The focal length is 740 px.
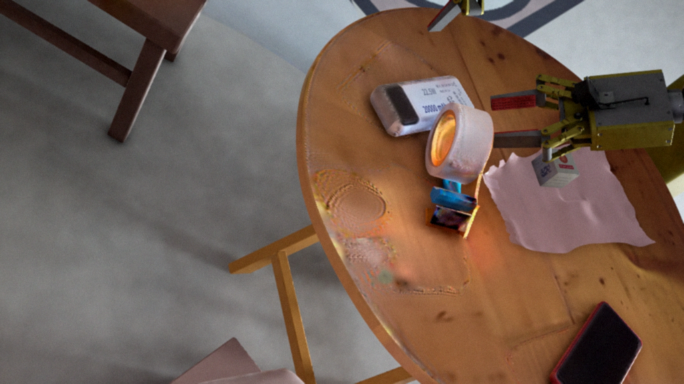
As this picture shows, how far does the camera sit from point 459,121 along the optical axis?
893mm

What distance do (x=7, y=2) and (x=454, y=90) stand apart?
0.782 meters

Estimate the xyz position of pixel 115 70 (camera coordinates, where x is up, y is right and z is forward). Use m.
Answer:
(0.212, -0.395, 1.297)

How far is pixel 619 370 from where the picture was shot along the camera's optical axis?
3.045 feet

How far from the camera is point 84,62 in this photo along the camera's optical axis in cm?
130.4

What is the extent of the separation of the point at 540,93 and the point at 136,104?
0.727 metres

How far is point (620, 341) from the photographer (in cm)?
95.5

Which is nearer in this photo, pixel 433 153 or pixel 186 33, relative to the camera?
pixel 433 153

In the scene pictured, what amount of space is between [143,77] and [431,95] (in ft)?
1.781

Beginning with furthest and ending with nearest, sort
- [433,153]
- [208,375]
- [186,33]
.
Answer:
[186,33]
[208,375]
[433,153]

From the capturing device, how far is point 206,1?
1227 millimetres

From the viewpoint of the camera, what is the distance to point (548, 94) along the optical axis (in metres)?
0.952

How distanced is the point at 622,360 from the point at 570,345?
7.9cm

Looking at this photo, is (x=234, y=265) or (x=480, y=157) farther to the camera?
(x=234, y=265)

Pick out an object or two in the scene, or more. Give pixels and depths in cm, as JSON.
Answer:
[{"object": "smartphone", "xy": [604, 358], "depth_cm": 92.6}, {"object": "pinkish sheet", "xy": [523, 202], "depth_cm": 101.5}, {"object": "white rounded block", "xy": [418, 99], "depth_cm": 97.9}, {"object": "wooden stool", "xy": [180, 16], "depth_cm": 117.5}, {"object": "tape dispenser", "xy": [449, 143], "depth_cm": 96.7}]

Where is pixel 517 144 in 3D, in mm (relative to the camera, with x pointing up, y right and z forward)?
(60, 221, 937)

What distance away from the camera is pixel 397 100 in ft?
3.144

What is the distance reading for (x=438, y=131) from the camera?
3.145 feet
